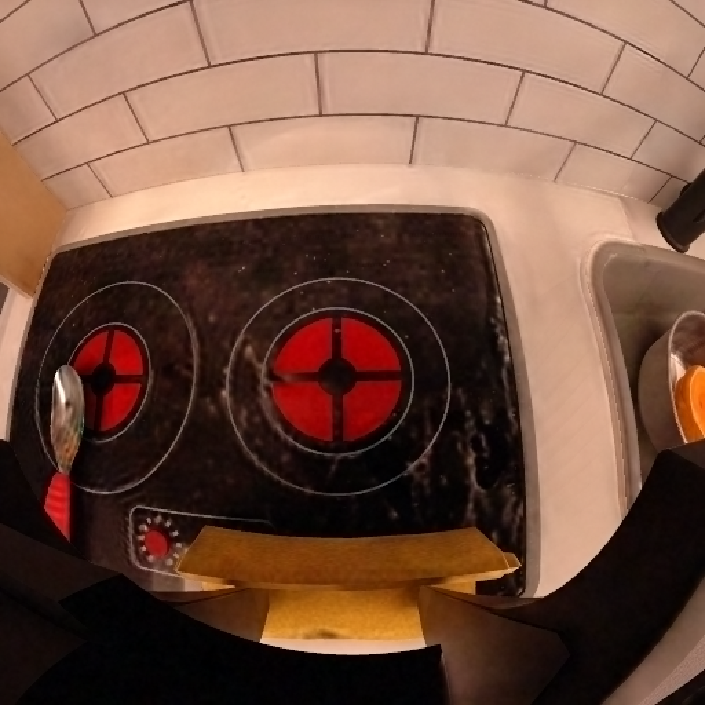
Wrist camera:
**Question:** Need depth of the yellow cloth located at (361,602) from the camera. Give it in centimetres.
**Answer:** about 10.6 cm

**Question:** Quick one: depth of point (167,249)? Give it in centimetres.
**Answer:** about 16.2 cm

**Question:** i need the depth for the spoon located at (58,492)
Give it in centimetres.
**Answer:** about 10.9 cm

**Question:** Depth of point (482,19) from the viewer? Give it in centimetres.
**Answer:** about 9.3 cm

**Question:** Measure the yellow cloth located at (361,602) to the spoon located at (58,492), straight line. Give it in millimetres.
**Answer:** about 140 mm

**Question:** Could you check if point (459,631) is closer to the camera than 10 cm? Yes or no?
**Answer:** yes

